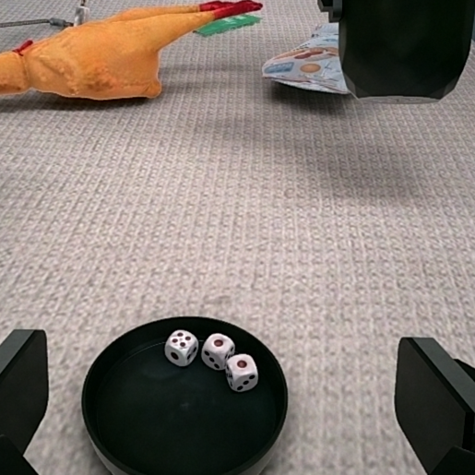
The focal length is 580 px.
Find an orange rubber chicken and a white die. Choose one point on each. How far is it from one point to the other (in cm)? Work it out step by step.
Orange rubber chicken: at (108, 74), depth ≈ 47.3 cm
White die: at (242, 381), depth ≈ 24.1 cm
Offset in the image plane ≈ 20.3 cm
Depth offset = 47.3 − 24.1 = 23.2 cm
Straight-line distance = √(offset in the image plane² + depth offset²) = √(20.3² + 23.2²) = 30.8 cm
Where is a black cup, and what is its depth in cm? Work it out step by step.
Position in the image: (418, 53)
Edges: (338, 28), (472, 38)
Span in the image = √((472 − 338)² + (38 − 28)²) = 134 px
Actual span ≈ 7.2 cm
Distance from the camera = focal length × actual span / span in the image = 580 × 7.2 / 134 = 31.2 cm
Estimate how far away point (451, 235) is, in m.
0.349
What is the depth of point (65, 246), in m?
0.339
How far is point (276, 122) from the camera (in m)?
0.476
